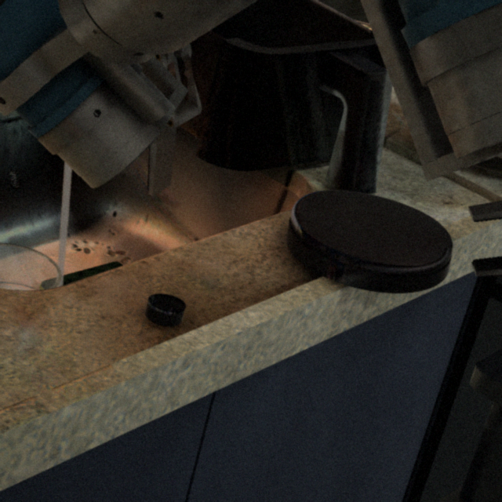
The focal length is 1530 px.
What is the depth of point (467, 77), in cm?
53.8
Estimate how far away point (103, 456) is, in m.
1.170
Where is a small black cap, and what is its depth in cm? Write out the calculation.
Location: (167, 309)
Endpoints: (146, 305), (183, 314)
Size in the image = √((183 − 146)² + (314 − 305)²) = 38 px
Physical size ≈ 2.9 cm
Distance from the camera = focal length × physical size ÷ size in the image = 1530 × 2.9 ÷ 38 = 116.8 cm
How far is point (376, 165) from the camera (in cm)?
146.1
